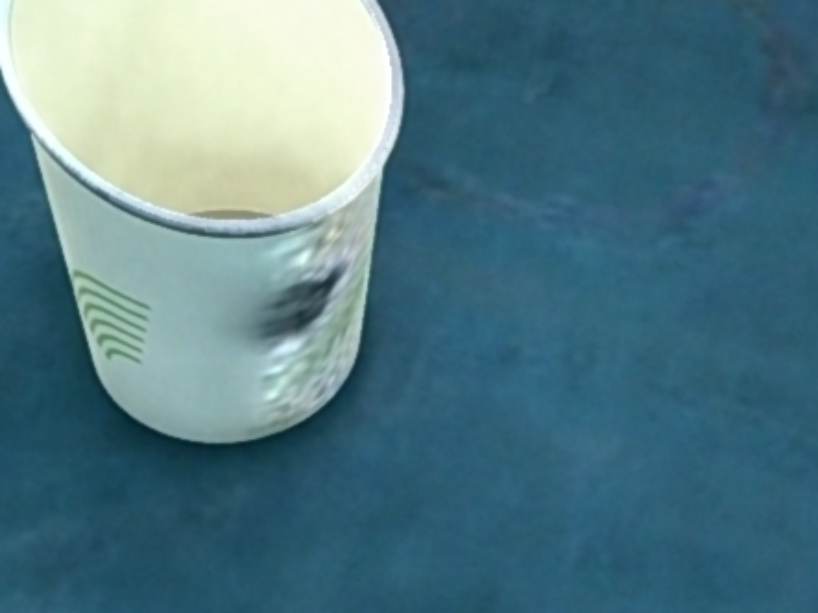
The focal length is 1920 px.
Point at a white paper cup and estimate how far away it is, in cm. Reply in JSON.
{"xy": [226, 84], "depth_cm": 36.7}
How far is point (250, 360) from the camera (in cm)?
33.5
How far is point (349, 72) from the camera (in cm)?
34.2
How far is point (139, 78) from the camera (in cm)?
36.1
